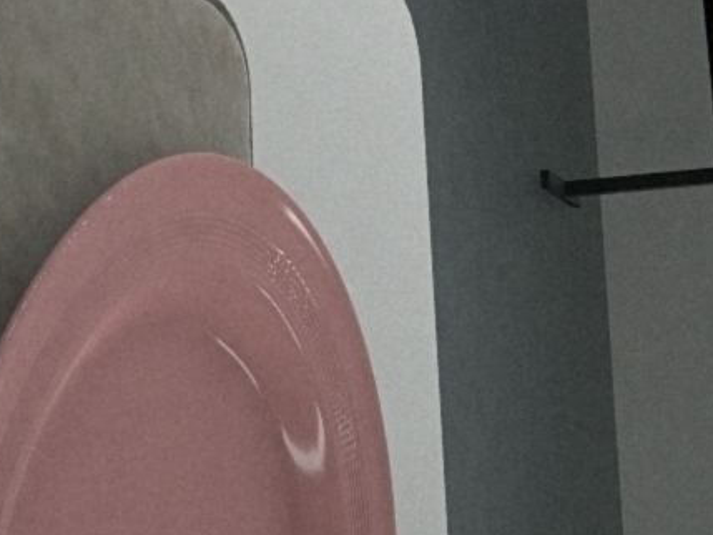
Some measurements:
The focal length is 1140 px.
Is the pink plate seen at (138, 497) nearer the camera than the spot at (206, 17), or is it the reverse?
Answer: That would be the pink plate seen at (138, 497).
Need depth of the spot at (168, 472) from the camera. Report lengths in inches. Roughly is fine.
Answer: That's 10 in.
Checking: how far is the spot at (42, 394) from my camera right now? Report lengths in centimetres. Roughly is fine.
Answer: 19 cm or so.
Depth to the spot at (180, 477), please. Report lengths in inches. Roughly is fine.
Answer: Roughly 10 in from the viewpoint.
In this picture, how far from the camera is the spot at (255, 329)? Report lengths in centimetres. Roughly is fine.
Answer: 29 cm from the camera.
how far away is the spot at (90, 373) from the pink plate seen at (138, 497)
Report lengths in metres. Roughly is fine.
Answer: 0.03 m
